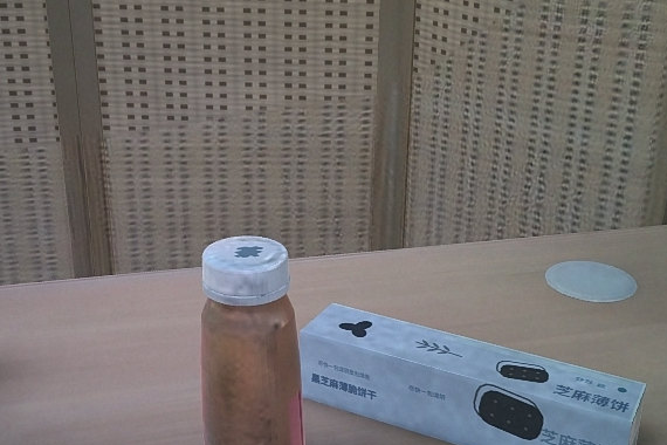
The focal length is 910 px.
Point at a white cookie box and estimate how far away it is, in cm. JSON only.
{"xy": [440, 375], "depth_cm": 53.4}
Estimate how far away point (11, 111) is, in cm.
140.5
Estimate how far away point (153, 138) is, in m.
1.445
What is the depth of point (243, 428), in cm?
42.3
